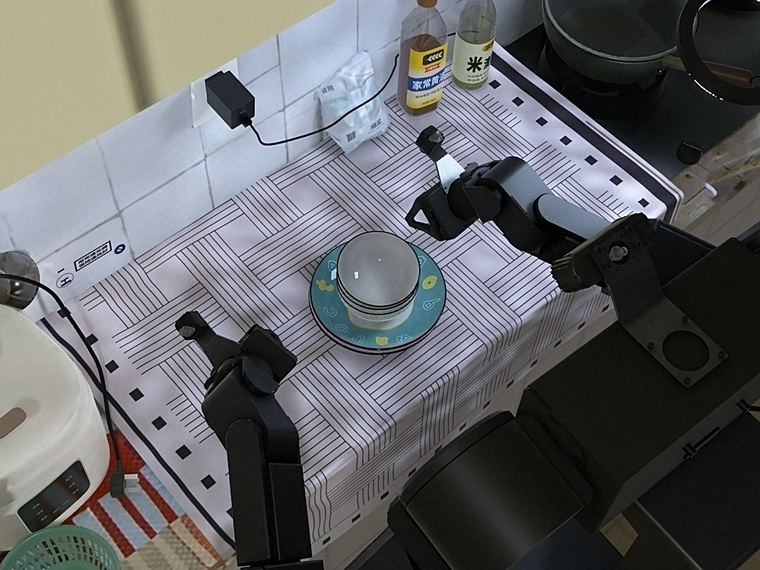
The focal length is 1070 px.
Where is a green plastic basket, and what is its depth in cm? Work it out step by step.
Pixel: (81, 531)
Edge pixels: (13, 547), (112, 547)
Apparent size = 112 - 13 = 99 px
Real size ~ 11.9 cm
Depth = focal length * real size / apparent size = 1070 * 11.9 / 99 = 128.6 cm
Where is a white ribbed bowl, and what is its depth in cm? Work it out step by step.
Pixel: (385, 282)
Edge pixels: (336, 269), (420, 269)
Apparent size = 420 - 336 = 84 px
Real size ~ 11.7 cm
Depth = focal length * real size / apparent size = 1070 * 11.7 / 84 = 149.0 cm
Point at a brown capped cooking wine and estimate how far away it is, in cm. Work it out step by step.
Pixel: (417, 37)
Edge pixels: (399, 57), (445, 60)
Apparent size = sqrt((445 - 399)**2 + (60 - 57)**2) = 46 px
Real size ~ 7.6 cm
Depth = focal length * real size / apparent size = 1070 * 7.6 / 46 = 176.8 cm
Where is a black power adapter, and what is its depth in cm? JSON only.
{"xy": [235, 105], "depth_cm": 141.5}
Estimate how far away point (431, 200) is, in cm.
136.2
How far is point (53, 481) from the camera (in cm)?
126.8
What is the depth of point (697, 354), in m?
0.909
